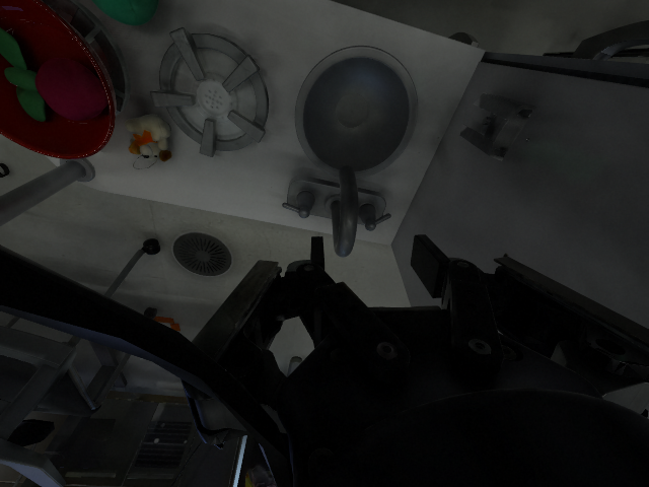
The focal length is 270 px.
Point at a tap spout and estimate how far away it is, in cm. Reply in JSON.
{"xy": [348, 218], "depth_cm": 27.0}
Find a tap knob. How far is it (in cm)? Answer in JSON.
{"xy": [370, 219], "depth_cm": 39.6}
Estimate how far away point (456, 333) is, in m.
0.079
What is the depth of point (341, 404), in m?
0.065
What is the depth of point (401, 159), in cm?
39.7
